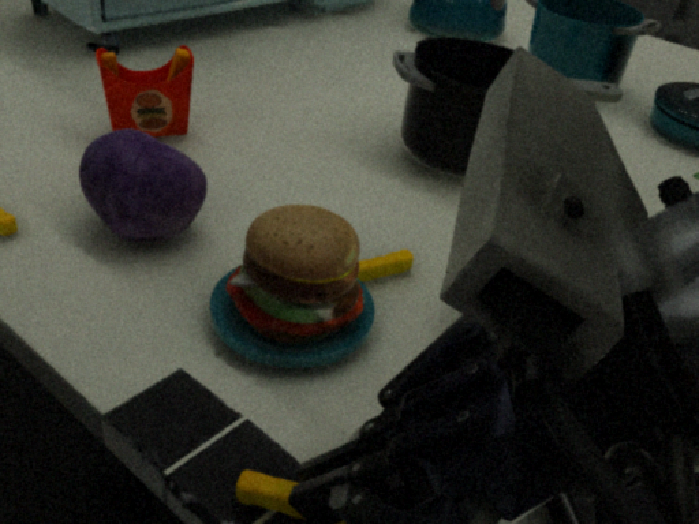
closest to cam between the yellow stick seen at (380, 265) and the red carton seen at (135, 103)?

The yellow stick is the nearer one.

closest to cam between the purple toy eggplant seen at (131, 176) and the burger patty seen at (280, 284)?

The burger patty is the nearer one.

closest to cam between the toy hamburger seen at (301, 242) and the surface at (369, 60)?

The toy hamburger seen at (301, 242) is the nearer one.

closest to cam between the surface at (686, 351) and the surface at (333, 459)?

The surface at (686, 351) is the nearer one.

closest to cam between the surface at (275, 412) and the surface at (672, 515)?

The surface at (672, 515) is the nearer one.

